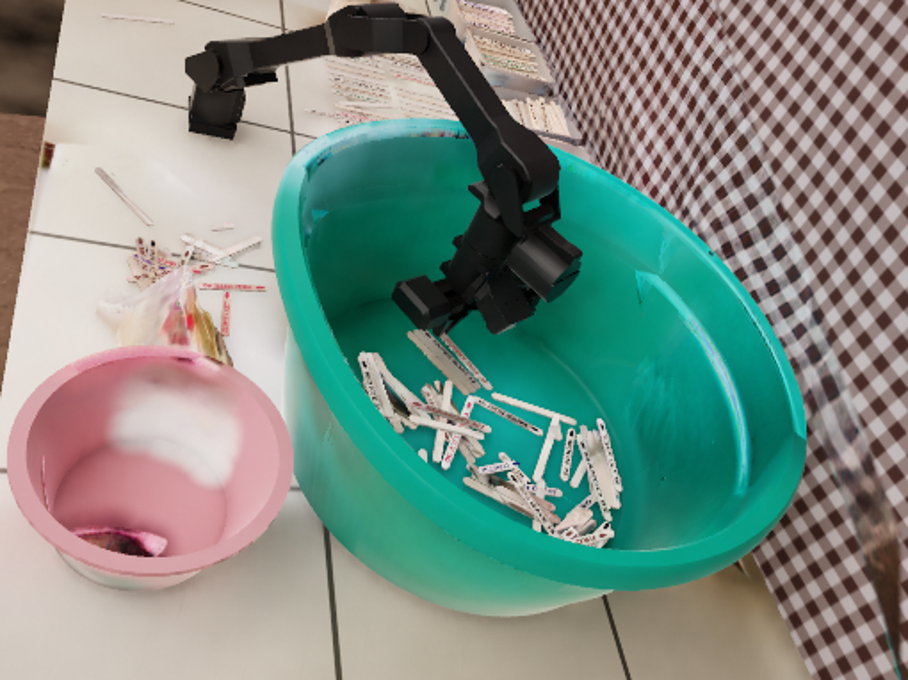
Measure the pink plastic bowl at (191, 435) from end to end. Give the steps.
Real size ≈ 22.1 cm
Endpoints: (28, 521), (270, 400)
Size in the image = √((270 - 28)² + (521 - 400)²) = 271 px
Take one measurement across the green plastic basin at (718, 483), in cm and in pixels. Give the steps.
Real size ≈ 54.6 cm
Endpoints: (283, 377), (781, 347)
Size in the image = √((781 - 283)² + (377 - 347)²) = 499 px
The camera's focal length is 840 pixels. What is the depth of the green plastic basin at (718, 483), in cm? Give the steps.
Depth = focal length · real size / size in the image = 840 · 54.6 / 499 = 91.9 cm
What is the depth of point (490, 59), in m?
1.618
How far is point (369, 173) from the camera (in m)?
0.934
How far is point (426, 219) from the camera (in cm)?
101.4
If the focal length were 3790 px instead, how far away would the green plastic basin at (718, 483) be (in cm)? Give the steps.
Depth = focal length · real size / size in the image = 3790 · 54.6 / 499 = 414.7 cm
